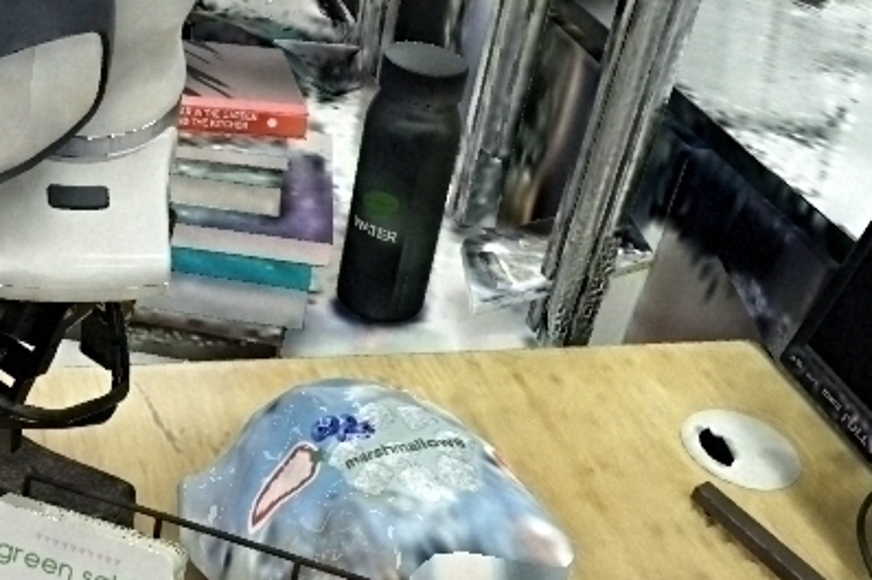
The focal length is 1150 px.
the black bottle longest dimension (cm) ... 23.4
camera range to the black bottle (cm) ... 96.6
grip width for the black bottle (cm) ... 7.8
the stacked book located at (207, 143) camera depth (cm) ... 90.6
